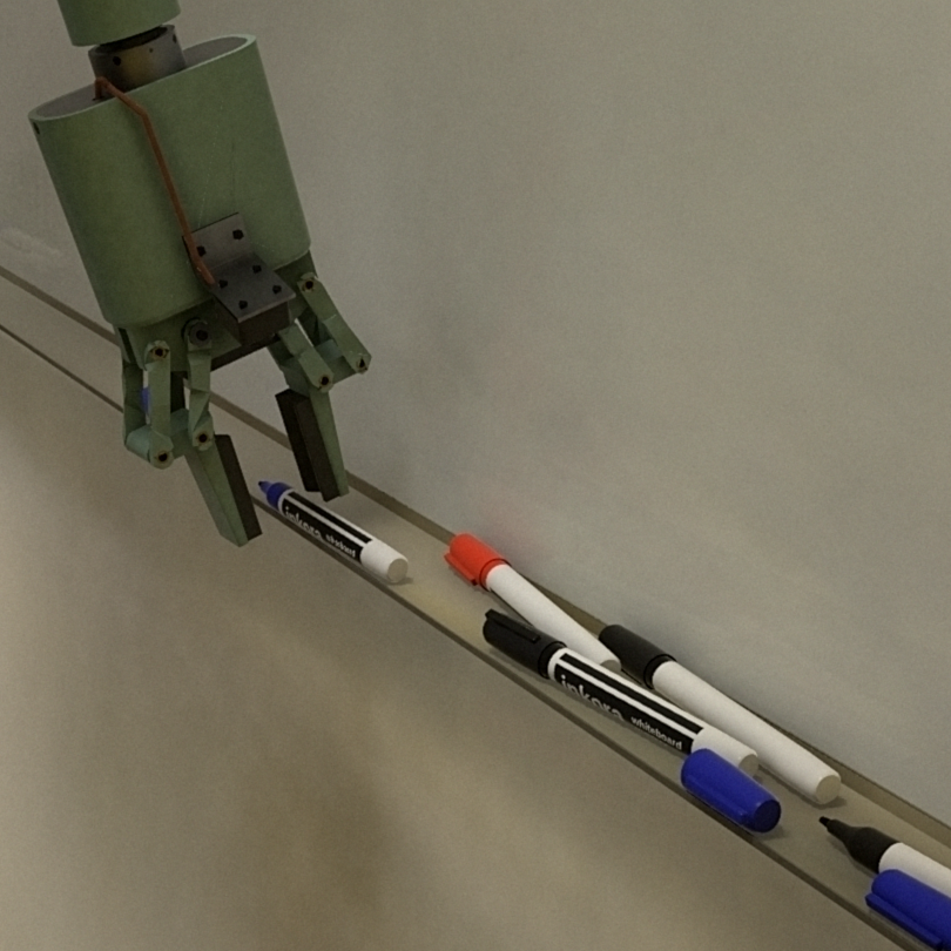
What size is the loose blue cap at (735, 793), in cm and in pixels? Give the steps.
Actual size ~ 3.8 cm
Opposite edges: (685, 760), (778, 822)
Size in pixels = sqrt((778 - 685)**2 + (822 - 760)**2) = 112 px
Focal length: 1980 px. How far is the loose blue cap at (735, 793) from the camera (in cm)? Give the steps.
Distance from the camera = focal length * actual size / size in pixels = 1980 * 3.8 / 112 = 67.2 cm
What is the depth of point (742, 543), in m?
0.70
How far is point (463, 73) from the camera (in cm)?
83.5
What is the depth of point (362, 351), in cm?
87.3
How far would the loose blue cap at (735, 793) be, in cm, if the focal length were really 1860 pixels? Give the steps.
Distance from the camera = focal length * actual size / size in pixels = 1860 * 3.8 / 112 = 63.1 cm
